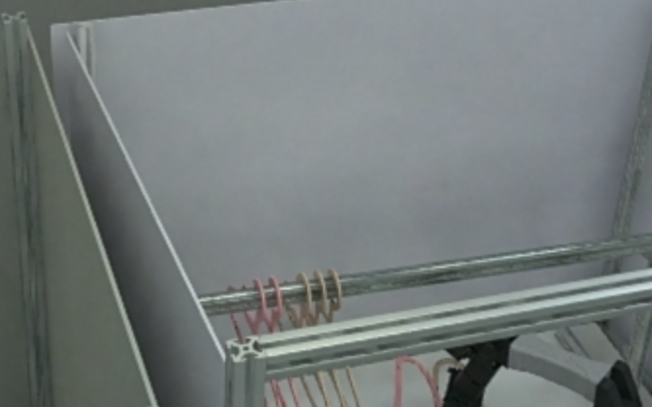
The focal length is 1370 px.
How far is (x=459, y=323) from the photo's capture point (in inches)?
66.92

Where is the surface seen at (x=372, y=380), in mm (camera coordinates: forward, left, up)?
(3092, -105, -395)

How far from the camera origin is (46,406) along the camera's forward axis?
9.492 ft

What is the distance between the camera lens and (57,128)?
2173 mm

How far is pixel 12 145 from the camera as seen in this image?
2523 millimetres

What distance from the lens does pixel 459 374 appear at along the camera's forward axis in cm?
270.5

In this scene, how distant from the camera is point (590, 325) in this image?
3301 mm

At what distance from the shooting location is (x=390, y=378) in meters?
3.101

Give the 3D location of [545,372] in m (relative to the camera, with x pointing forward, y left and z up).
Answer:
(2.557, -0.404, -0.311)

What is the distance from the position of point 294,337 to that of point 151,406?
0.625 feet

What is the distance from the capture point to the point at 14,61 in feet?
7.949

